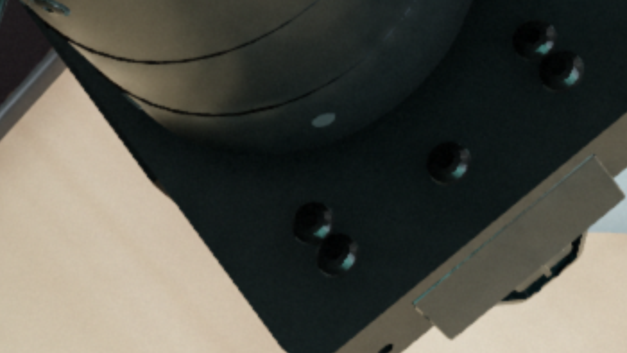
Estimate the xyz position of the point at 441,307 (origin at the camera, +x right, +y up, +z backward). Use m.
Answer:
(0.017, -0.017, -0.371)

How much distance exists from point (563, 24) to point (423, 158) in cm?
2.6

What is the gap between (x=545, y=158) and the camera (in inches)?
14.28

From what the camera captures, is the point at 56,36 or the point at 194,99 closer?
the point at 194,99

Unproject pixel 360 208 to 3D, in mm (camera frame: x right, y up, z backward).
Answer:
(6, -4, -370)

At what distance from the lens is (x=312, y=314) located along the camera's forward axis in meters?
0.367

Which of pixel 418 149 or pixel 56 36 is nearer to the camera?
pixel 418 149

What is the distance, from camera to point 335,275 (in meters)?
0.367

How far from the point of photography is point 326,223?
1.211 ft

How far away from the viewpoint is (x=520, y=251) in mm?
372

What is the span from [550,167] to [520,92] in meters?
0.012

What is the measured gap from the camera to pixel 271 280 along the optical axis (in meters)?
0.371

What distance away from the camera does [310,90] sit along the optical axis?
0.361 meters

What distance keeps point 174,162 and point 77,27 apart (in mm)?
42

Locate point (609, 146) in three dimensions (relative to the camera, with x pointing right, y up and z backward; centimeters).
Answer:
(3.9, 0.4, -36.5)

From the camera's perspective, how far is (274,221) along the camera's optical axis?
37.4 cm

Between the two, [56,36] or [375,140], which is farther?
[56,36]

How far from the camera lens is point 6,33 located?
1.658 ft

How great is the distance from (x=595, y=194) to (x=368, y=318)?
3.5cm

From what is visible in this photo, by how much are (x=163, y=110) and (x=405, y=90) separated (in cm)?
3.2
